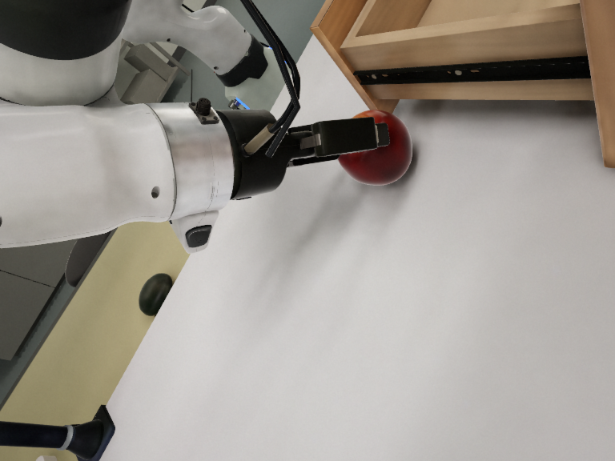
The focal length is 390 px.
**Question:** What's the depth of the surface at (94, 241) in this frame? [millimeters] Answer in JSON.
**Answer:** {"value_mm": 1700}

**Question:** Not the pixel distance, the real one: how far is the surface at (239, 315) from the surface at (94, 241)? [millimeters] Answer in JSON.
**Answer:** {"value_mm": 1456}

**Question:** Compute the depth of the surface at (239, 315) in camera coordinates. [millimeters] Answer in JSON.
**Answer:** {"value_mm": 514}

**Question:** From the camera, how far is the surface at (419, 362)? [millimeters] Answer in JSON.
**Answer:** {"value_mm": 345}

**Question:** How far off is the surface at (98, 265) from whoever took this picture? [millimeters] Answer in JSON.
**Answer:** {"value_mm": 1021}

**Question:** Which is closer to the camera if you compare the surface at (219, 230) and the surface at (24, 190)? Answer in JSON.
**Answer:** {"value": "surface at (24, 190)"}

**Question:** Work out how far the surface at (361, 208) is from the camera's viewpoint. [millimeters] Answer in JSON.
**Answer:** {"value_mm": 466}

